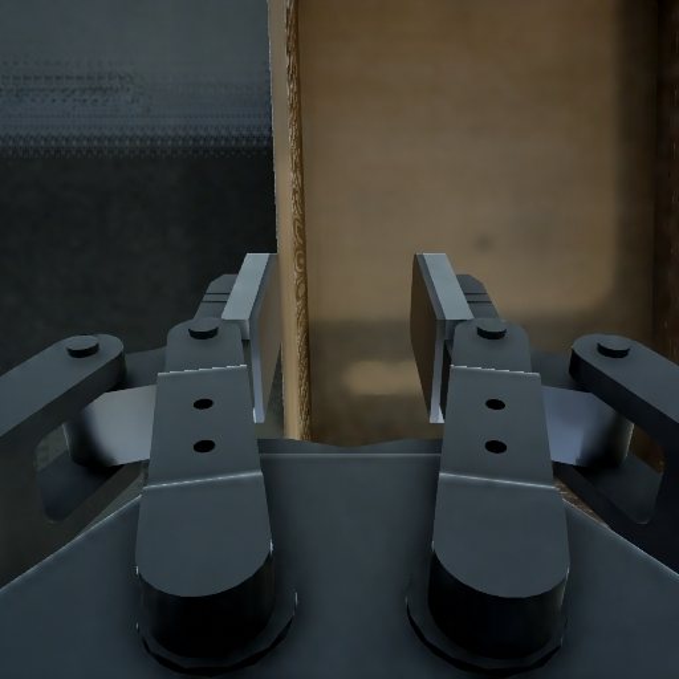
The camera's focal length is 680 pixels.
* **TCP correction for the surface at [541, 52]:** 84 millimetres right, 38 millimetres up
* **the surface at [637, 57] distance (gripper tips):** 222 millimetres
* **left/right shift for the surface at [206, 101]:** 57 millimetres left
* **forward distance from fingertips along the gripper's axis to the surface at [541, 52]:** 176 millimetres
* **remaining gripper advance to the surface at [206, 101]:** 157 millimetres
